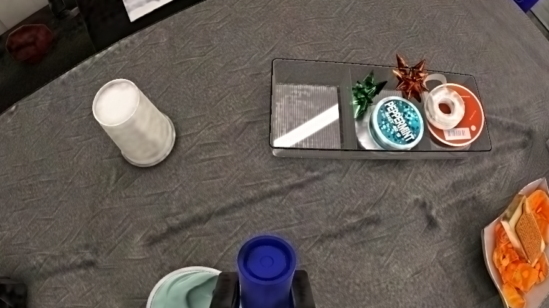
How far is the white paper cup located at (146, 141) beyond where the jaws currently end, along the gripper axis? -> 0.268m
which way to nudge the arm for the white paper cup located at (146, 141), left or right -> left
